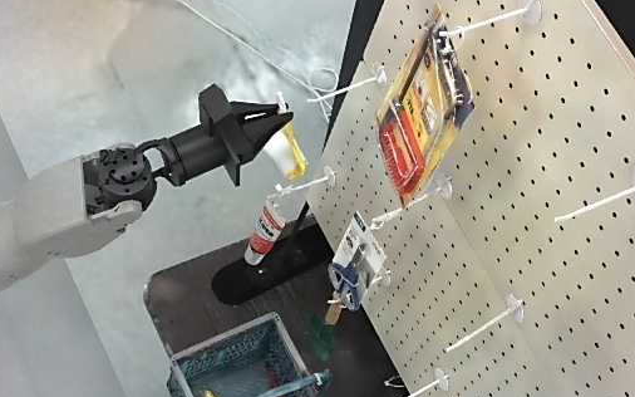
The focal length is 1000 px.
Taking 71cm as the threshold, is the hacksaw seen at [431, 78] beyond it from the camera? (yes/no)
Yes
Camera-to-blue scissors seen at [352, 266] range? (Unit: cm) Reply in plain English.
About 135cm from the camera.
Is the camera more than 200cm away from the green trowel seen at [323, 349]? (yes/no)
No
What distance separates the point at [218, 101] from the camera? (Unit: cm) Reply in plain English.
Its depth is about 114cm.
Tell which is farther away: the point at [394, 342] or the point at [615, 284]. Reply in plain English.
The farther one is the point at [394, 342].
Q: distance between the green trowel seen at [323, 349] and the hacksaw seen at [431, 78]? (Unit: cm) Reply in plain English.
Just about 71cm.
